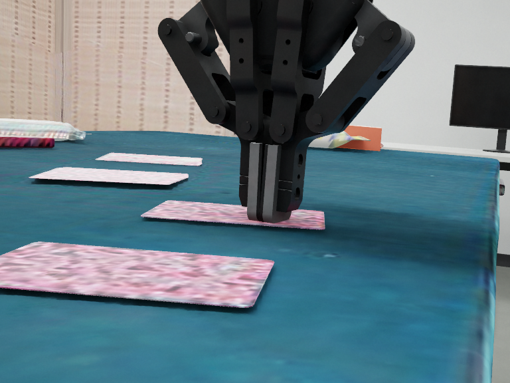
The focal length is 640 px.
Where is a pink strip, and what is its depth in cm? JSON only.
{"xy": [131, 178], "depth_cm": 43.6}
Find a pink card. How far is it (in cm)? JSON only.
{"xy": [174, 213], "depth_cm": 31.0}
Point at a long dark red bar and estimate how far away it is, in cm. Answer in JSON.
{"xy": [12, 141], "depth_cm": 64.0}
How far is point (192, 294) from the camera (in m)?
0.178
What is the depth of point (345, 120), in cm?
30.1
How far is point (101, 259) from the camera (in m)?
0.210
